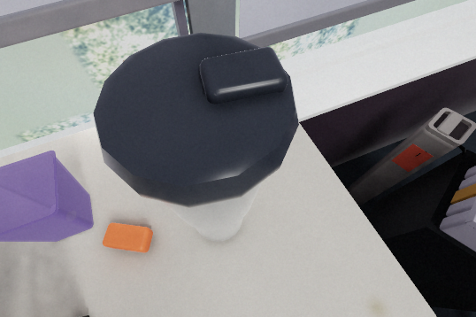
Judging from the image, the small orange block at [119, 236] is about 0.053 m long.
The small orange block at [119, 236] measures 0.028 m across.
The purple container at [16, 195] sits 0.258 m from the camera.
